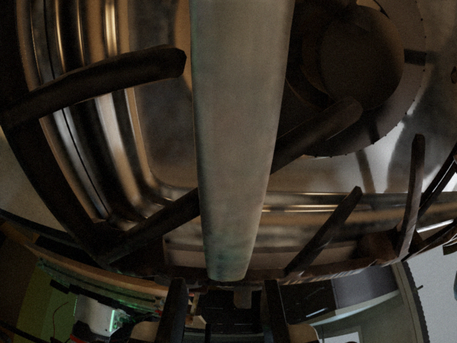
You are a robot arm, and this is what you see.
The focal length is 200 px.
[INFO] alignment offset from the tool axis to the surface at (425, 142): 196 millimeters right, 75 millimeters up
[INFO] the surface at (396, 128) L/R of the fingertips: right
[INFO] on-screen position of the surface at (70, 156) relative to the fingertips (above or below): above
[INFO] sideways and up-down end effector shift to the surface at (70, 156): 92 millimeters left, 68 millimeters up
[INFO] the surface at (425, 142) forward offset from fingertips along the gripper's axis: 59 millimeters
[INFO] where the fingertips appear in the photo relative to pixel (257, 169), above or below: below
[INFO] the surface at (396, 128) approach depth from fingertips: 56 millimeters
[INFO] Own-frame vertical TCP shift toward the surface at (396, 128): up
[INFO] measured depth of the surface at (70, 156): 91 millimeters
